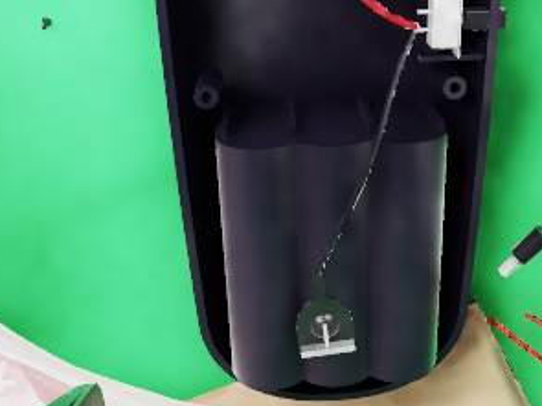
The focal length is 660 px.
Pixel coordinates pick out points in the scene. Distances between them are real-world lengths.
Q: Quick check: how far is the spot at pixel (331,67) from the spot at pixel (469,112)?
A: ~2.9 centimeters
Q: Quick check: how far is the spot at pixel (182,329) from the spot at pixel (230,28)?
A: ~8.0 centimeters
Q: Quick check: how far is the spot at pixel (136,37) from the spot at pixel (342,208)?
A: ~5.8 centimeters
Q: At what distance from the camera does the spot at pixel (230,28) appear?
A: ~12.6 centimeters
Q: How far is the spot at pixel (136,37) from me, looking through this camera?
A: ~13.7 centimeters
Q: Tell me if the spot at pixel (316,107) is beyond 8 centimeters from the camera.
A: yes
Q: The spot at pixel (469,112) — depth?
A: ~12.2 centimeters
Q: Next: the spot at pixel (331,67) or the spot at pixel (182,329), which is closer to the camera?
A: the spot at pixel (331,67)
